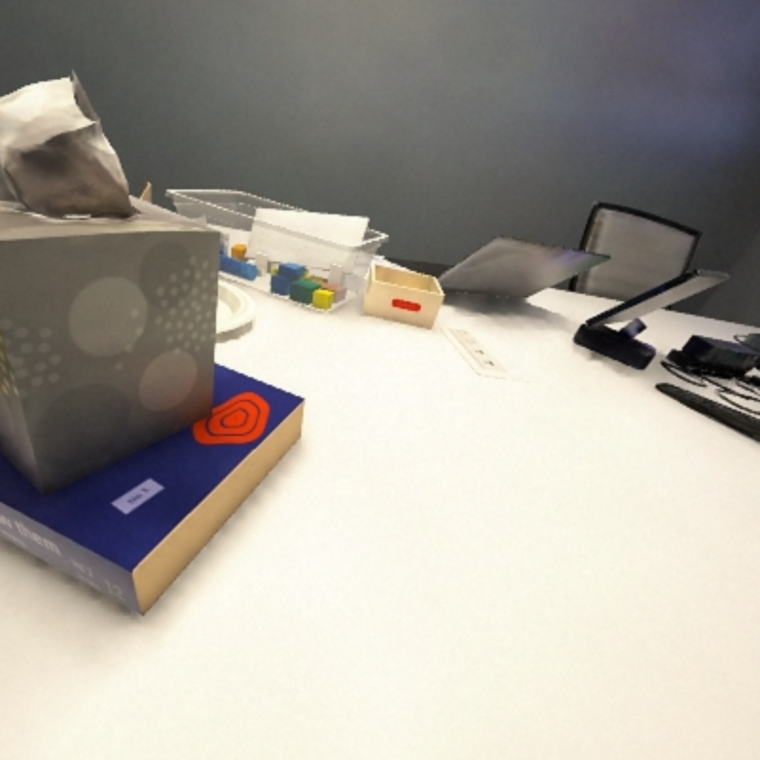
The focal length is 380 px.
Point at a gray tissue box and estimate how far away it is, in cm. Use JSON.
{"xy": [40, 378], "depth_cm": 17.2}
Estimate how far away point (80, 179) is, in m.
0.180
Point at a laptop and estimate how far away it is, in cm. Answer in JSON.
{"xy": [489, 273], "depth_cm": 83.9}
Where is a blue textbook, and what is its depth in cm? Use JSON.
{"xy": [163, 529], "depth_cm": 20.0}
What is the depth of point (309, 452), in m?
0.344
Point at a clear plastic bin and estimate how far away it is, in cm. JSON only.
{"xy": [285, 260], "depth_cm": 60.1}
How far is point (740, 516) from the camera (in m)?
0.407
